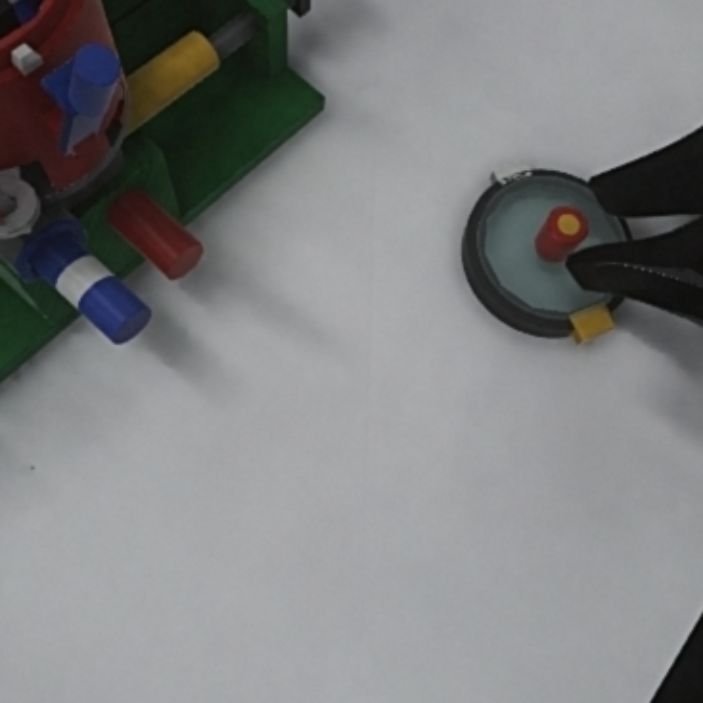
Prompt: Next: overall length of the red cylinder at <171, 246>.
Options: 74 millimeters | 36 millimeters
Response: 36 millimeters

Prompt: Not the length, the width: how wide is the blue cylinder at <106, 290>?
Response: 16 millimeters

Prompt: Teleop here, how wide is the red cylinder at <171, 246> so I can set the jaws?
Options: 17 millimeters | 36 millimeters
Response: 17 millimeters

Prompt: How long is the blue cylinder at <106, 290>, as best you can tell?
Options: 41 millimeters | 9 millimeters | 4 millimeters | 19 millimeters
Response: 41 millimeters

